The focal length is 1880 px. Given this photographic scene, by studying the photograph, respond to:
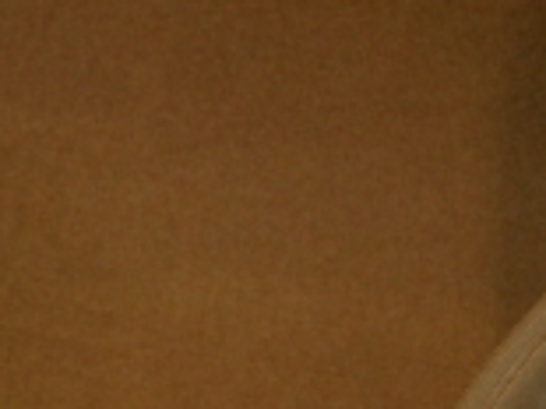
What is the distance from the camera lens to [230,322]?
0.719ft

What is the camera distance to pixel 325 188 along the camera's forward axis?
0.720 ft

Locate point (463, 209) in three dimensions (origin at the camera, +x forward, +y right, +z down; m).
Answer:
(0.215, 0.022, 0.001)

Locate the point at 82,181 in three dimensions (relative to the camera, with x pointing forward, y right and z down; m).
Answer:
(0.228, -0.023, -0.003)

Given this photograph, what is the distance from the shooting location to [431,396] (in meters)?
0.211

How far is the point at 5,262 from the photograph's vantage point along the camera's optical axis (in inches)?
9.00

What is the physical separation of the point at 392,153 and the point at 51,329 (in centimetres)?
4.6

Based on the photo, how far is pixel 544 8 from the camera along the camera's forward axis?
21.7 cm

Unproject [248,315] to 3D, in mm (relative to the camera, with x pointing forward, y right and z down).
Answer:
(219, -3, 13)

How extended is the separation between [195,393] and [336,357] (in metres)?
0.017

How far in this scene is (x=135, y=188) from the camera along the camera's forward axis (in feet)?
0.741

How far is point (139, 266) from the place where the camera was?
0.734ft

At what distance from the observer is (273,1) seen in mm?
226

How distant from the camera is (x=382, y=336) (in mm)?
214
